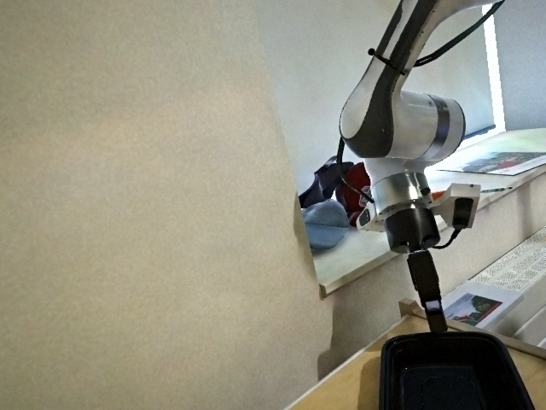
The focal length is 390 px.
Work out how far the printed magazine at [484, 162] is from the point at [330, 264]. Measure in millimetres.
Roughly 730 mm in a straight line.
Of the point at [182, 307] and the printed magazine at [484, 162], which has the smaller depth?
The point at [182, 307], by the look of it.
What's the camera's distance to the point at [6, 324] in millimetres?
The camera is 450 mm from the point at [6, 324].
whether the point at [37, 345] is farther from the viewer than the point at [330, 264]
no
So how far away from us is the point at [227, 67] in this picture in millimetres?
566 mm or so.
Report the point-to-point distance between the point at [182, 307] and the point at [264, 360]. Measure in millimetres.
It comes to 175 mm.
